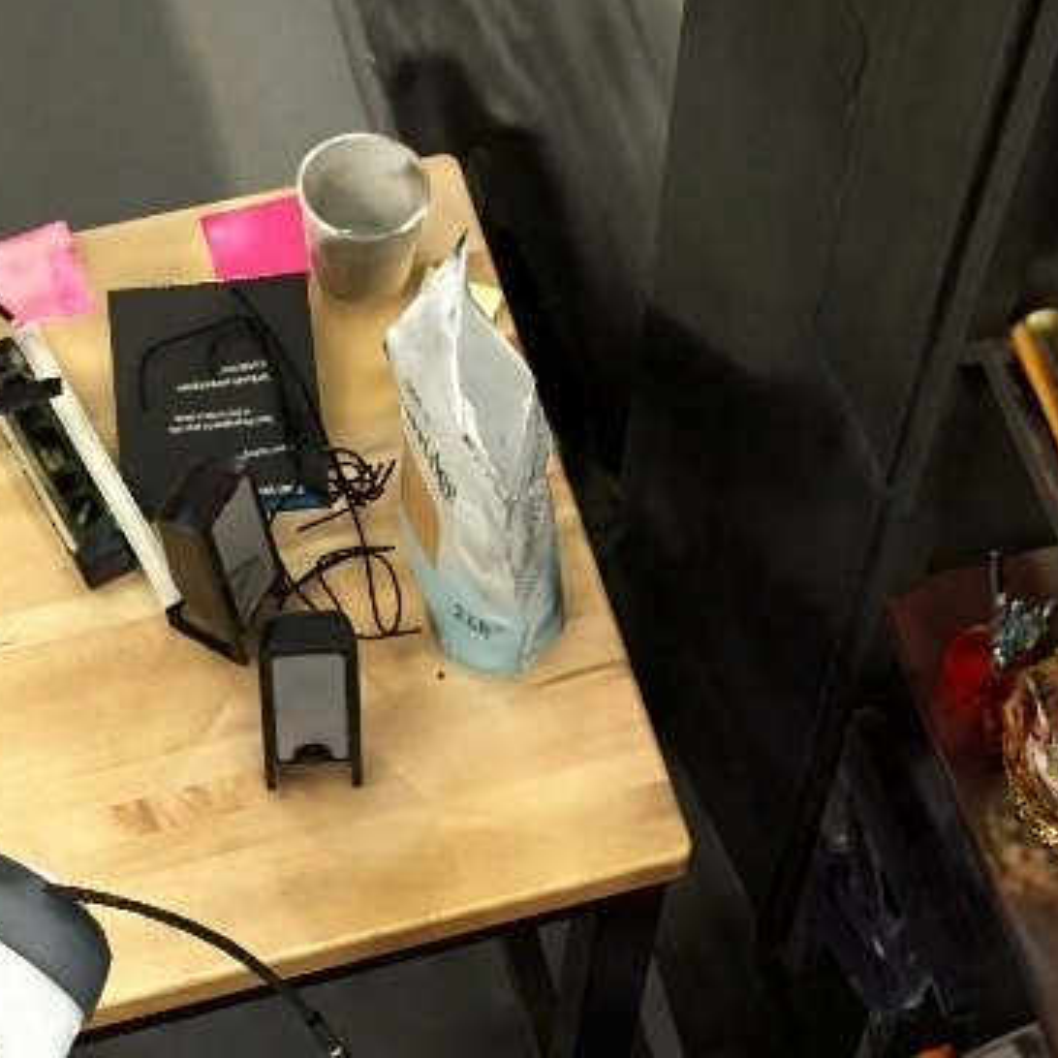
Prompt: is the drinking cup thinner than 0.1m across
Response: yes

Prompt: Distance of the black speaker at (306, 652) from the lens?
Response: roughly 1.80m

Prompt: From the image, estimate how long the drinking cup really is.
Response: roughly 0.13m

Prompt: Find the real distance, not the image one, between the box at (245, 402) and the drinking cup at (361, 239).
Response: roughly 0.15m

